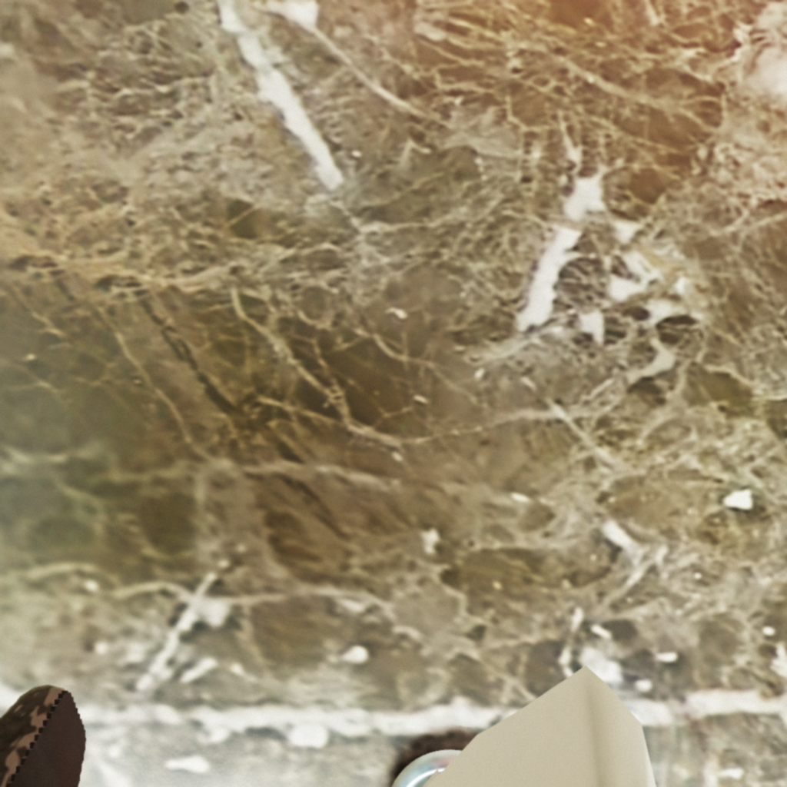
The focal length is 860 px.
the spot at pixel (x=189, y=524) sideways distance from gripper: Left 0.036m.
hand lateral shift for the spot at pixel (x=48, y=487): Left 0.069m.
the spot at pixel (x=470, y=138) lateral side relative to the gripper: Right.
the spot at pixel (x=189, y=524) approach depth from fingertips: 0.074m.
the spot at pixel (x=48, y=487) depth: 0.196m.
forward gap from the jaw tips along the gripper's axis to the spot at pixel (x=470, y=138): 0.130m.
